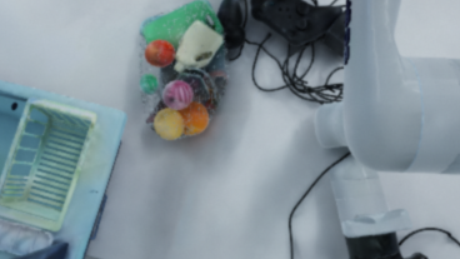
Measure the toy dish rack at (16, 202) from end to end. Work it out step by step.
Actual size ≈ 18.8 cm
Opposite edges: (24, 222), (64, 104)
Apparent size = √((64 - 24)² + (222 - 104)²) = 125 px
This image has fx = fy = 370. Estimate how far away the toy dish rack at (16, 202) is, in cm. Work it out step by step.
Depth = focal length · actual size / apparent size = 370 · 18.8 / 125 = 55.6 cm
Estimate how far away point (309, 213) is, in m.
0.622
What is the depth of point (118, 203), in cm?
66.5
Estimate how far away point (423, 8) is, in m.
0.659
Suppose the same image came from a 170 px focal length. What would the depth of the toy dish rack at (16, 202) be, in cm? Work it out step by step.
Depth = focal length · actual size / apparent size = 170 · 18.8 / 125 = 25.6 cm
